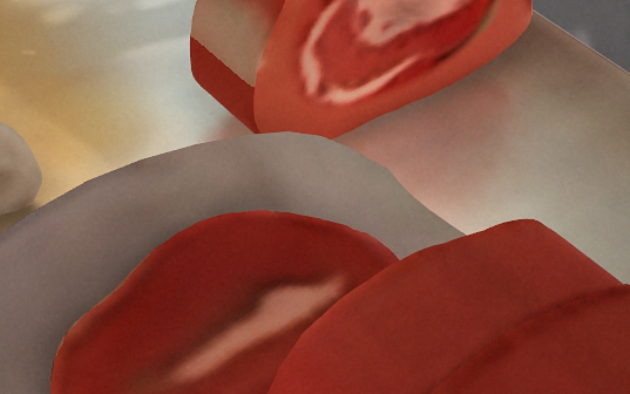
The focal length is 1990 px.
The distance between the lens and the point at x=455, y=345 is 37.3 cm.
From the lens, the point at x=211, y=76 is about 51.8 cm away.
The nearer to the camera, of the point at x=313, y=366 and the point at x=229, y=316, is the point at x=313, y=366.
The depth at the point at x=74, y=256 is 45.6 cm.
The estimated distance from the point at x=229, y=316 to the point at x=74, y=256 is 3.8 cm.
Along the camera's viewing axis, the point at x=187, y=386 is 43.5 cm out.
The distance from the camera to the point at x=227, y=300 is 45.4 cm.
